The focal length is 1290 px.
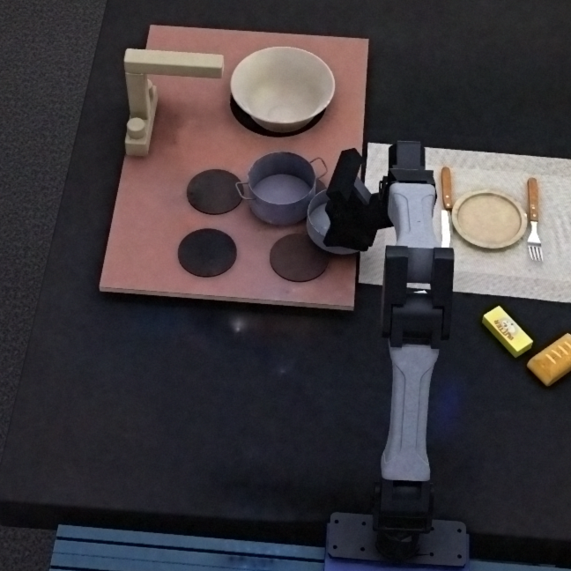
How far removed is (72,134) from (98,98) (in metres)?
1.057

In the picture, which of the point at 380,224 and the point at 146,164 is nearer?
the point at 380,224

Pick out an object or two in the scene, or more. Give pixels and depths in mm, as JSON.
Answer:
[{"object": "yellow butter", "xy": [501, 330], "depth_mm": 2078}, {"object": "beige round plate", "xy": [478, 215], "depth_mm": 2228}, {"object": "orange brown bread", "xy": [543, 367], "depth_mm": 2033}, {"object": "knife", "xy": [446, 214], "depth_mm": 2232}, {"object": "beige sink bowl", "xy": [258, 90], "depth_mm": 2359}, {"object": "grey deep pot", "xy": [282, 191], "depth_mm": 2203}]

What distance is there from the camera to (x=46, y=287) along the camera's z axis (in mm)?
2141

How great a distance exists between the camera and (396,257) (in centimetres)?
168.8

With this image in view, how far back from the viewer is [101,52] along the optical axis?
2.453m

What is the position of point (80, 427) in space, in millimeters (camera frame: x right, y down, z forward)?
(-316, 220, 1993)

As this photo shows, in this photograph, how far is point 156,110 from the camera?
2314 mm

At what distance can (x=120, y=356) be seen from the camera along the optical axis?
206.7 centimetres

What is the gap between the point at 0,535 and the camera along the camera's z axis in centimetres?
276.8

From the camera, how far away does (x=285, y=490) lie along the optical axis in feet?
6.353

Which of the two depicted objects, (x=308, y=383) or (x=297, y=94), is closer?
(x=308, y=383)

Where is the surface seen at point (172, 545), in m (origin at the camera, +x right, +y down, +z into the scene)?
(-0.166, 0.381, 1.891)

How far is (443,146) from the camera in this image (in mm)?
2329

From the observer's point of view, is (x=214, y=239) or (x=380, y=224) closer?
(x=380, y=224)

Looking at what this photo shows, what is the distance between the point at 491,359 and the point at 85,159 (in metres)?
0.802

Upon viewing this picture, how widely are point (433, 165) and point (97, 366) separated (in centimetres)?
70.5

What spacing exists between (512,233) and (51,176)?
151.7 cm
